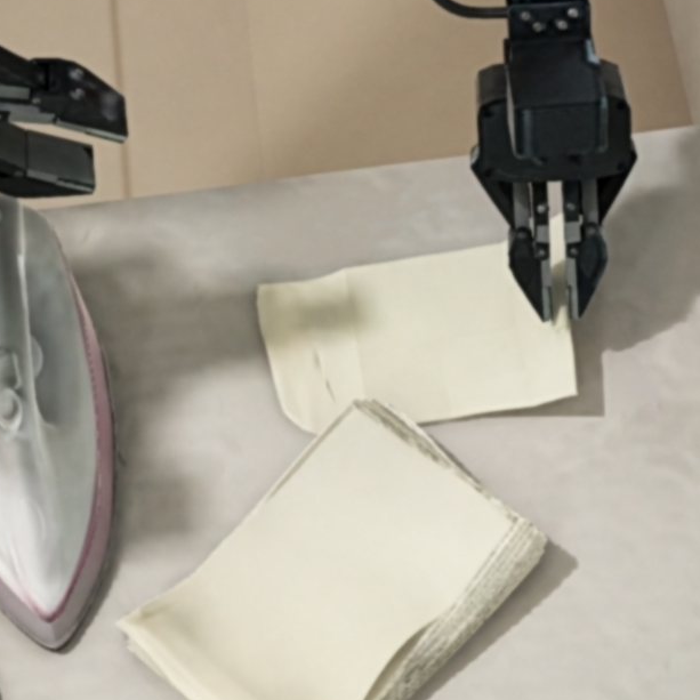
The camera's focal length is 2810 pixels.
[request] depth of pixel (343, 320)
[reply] roughly 5.2ft
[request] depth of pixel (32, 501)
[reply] roughly 4.7ft
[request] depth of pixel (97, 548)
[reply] roughly 4.9ft
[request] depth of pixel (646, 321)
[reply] roughly 5.1ft
